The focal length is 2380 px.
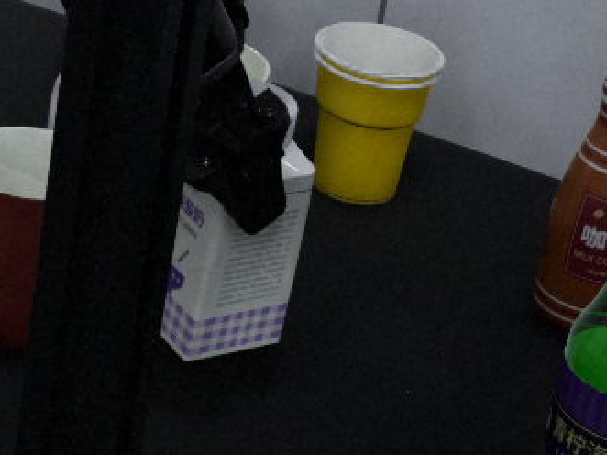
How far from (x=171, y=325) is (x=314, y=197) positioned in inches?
10.68

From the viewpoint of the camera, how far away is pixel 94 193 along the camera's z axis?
68.9 cm

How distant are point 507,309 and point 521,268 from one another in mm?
52

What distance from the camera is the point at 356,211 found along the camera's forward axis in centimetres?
136.6

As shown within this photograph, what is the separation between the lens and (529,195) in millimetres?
1424

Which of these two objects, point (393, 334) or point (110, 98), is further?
point (393, 334)

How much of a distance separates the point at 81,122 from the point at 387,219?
2.289ft

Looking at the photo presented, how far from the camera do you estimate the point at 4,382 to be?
1.140 meters

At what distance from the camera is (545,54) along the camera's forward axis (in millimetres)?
1427

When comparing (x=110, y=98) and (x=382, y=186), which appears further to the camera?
(x=382, y=186)

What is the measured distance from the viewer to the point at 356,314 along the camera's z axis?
1258 mm

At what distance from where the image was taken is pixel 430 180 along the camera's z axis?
141.9cm

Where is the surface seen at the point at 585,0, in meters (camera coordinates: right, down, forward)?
(0.166, -0.133, 1.404)

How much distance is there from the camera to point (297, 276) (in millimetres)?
1285

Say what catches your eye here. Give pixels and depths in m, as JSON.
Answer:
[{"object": "yellow paper cup", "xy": [378, 114], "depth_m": 1.340}]

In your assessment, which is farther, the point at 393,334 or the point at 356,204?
the point at 356,204

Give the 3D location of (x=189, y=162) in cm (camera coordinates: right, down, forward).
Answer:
(-4.9, -2.8, 102.1)

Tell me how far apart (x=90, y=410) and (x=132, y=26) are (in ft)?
0.407
